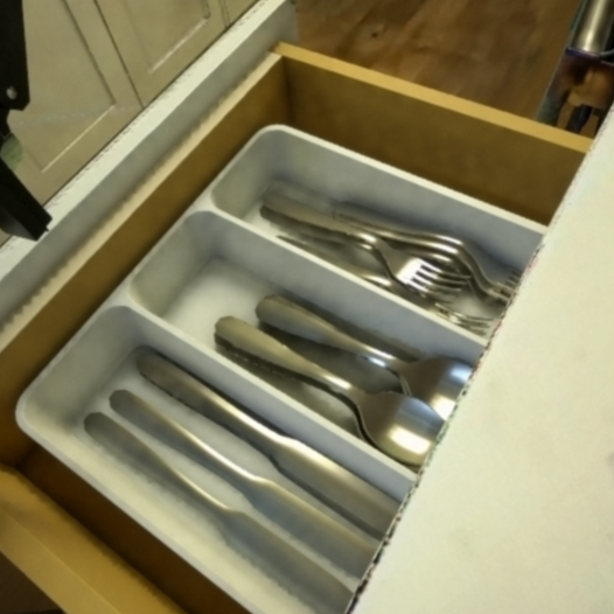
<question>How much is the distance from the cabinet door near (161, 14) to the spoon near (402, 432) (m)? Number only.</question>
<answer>1.474</answer>
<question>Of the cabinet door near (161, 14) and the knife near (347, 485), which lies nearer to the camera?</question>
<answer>knife</answer>
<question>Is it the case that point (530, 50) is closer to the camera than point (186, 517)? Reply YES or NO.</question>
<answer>NO.</answer>
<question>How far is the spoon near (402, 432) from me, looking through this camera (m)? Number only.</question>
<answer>0.305</answer>
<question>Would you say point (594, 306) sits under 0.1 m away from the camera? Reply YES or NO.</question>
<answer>NO.</answer>
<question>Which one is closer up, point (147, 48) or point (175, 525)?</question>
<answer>point (175, 525)</answer>
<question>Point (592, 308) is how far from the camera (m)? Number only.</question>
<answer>0.176</answer>
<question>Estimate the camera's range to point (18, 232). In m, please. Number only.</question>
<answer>0.215</answer>
